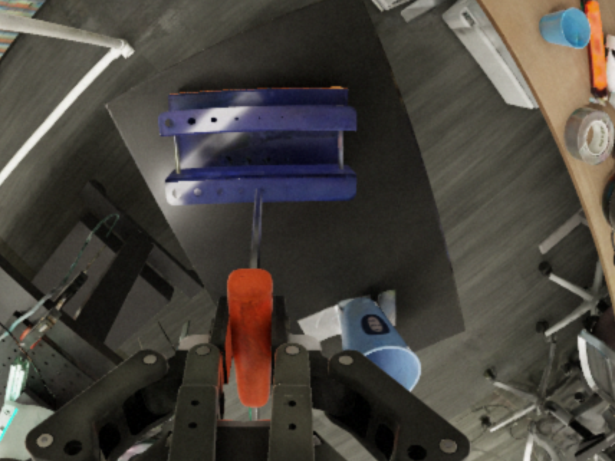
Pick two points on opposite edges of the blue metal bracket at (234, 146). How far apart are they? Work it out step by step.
True span ≈ 19.6 cm
Endpoints: (174, 148), (343, 143)
Span in the image = √((343 − 174)² + (148 − 143)²) = 169 px
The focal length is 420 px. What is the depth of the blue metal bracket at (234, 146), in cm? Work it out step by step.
Depth = focal length × true span / span in the image = 420 × 19.6 / 169 = 48.7 cm
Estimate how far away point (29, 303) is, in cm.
54.0
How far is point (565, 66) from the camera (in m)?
0.622
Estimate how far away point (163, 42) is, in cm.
124.7
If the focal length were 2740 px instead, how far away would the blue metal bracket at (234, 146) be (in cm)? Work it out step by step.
Depth = focal length × true span / span in the image = 2740 × 19.6 / 169 = 317.8 cm
